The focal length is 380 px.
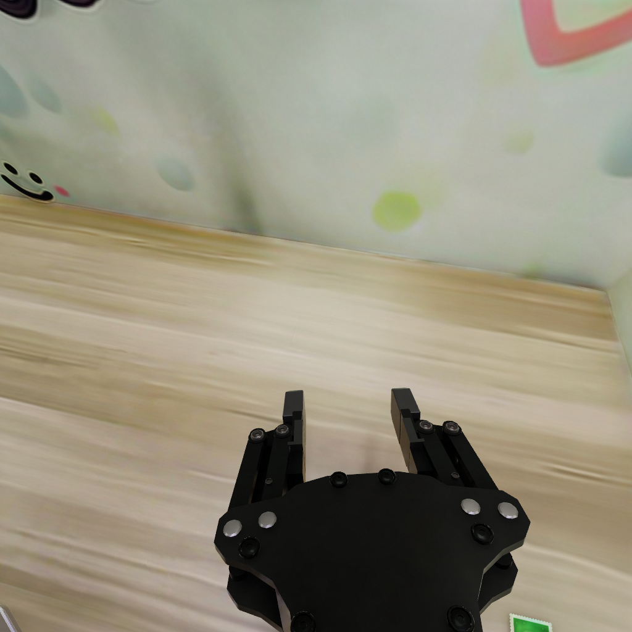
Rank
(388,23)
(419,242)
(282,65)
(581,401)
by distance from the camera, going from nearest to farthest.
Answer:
(388,23) → (282,65) → (581,401) → (419,242)

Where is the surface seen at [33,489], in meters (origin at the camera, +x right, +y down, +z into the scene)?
(-0.205, 0.126, 0.279)

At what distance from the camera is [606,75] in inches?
9.33

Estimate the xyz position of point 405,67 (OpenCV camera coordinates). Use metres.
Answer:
(0.059, -0.164, 0.253)

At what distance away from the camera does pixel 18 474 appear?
0.934 ft

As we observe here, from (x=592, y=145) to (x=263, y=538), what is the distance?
0.323 meters

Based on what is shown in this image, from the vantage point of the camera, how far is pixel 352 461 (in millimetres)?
289

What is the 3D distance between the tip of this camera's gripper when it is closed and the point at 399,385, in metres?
0.154

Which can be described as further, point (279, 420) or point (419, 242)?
point (419, 242)

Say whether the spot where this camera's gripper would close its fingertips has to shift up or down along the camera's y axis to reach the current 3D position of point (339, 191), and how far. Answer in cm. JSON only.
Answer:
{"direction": "up", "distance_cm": 15.3}

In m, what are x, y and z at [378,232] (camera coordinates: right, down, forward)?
(0.061, -0.082, 0.379)

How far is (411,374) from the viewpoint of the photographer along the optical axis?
329mm

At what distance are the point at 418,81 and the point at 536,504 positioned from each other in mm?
305

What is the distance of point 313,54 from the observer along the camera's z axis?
252 mm

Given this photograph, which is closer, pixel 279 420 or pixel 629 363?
pixel 279 420

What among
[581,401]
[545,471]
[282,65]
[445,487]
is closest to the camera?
[445,487]

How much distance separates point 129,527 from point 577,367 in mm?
375

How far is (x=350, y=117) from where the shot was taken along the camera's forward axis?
286 millimetres

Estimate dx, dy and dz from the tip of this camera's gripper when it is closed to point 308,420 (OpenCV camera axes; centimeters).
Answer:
(-2.1, 4.3, 12.6)

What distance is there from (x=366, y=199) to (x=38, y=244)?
0.351 meters

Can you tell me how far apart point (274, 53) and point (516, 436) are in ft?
1.073

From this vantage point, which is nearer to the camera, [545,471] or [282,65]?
[282,65]

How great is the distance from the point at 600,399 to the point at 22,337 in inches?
19.84

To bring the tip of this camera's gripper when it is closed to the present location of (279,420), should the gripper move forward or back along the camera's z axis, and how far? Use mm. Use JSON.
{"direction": "forward", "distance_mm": 126}

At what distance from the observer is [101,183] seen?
1.314ft

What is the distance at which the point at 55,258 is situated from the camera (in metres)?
0.401

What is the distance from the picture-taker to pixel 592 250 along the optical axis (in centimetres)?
34.2
